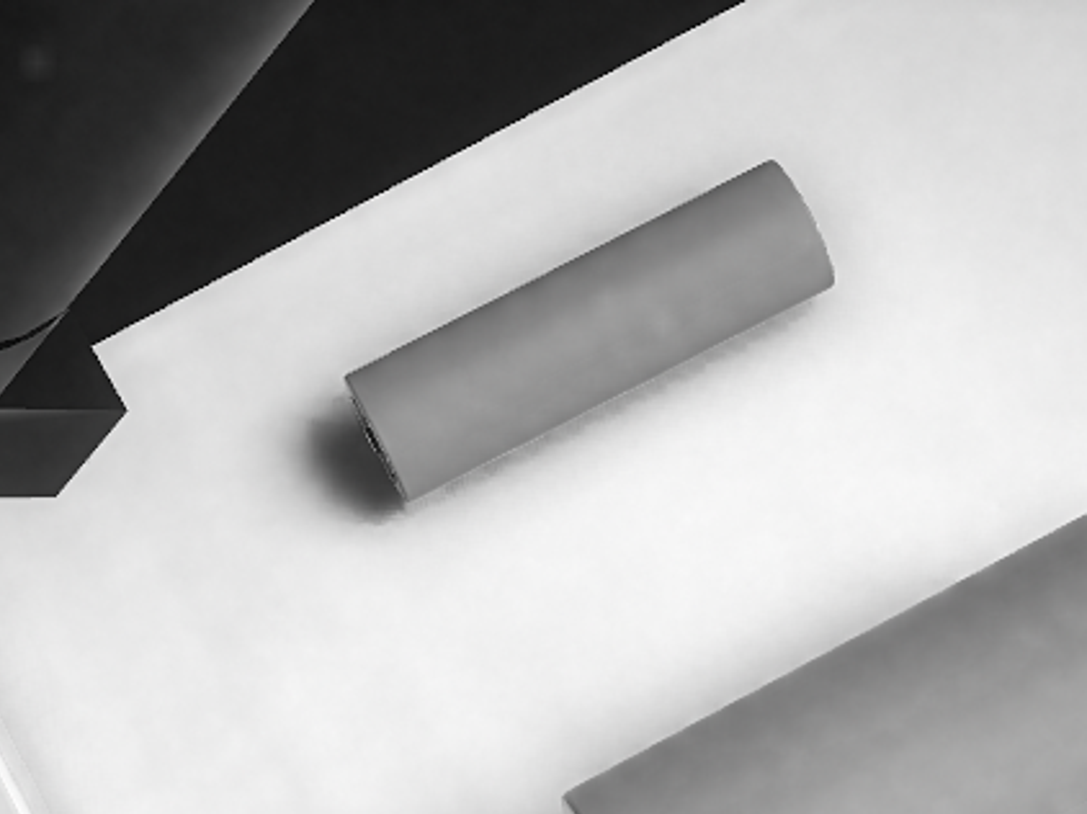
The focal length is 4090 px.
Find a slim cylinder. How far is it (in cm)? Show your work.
Position in the image: (616, 320)
Endpoints: (371, 442), (813, 216)
Size in pixels = sqrt((813 - 371)^2 + (442 - 216)^2) = 496 px
Physical size ≈ 5.0 cm
Distance from the camera = focal length * physical size / size in pixels = 4090 * 5.0 / 496 = 41.2 cm
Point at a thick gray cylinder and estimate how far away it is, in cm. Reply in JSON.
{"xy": [797, 786], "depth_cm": 37.1}
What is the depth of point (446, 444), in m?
0.409
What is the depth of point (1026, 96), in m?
0.429
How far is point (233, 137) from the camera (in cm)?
44.3
